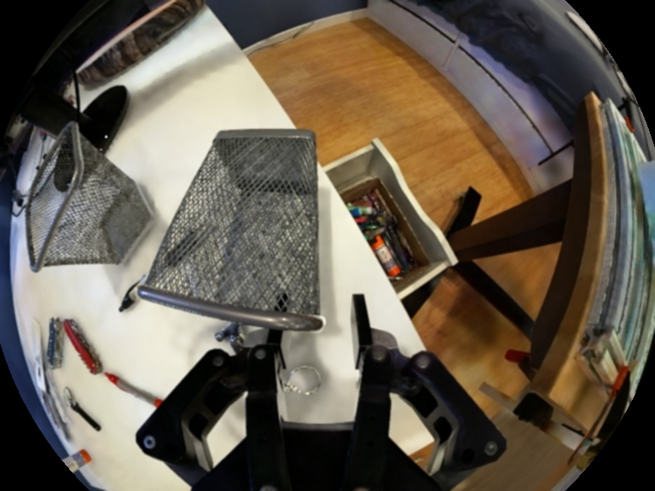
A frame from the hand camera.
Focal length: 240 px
**Question:** Need to align with the mesh pen holder at (134, 193): what's my horizontal and vertical correction (millimetres)? Just the number. Count right and up as positive.
**Answer:** (-180, 58)

**Question:** can u tell if the big glue stick at (384, 252) is left or right of gripper
**Answer:** right

**Question:** how far do I still have to push forward to be even with the mesh pen holder at (134, 193)
In millimetres, please. Just the number.
**Answer:** 69

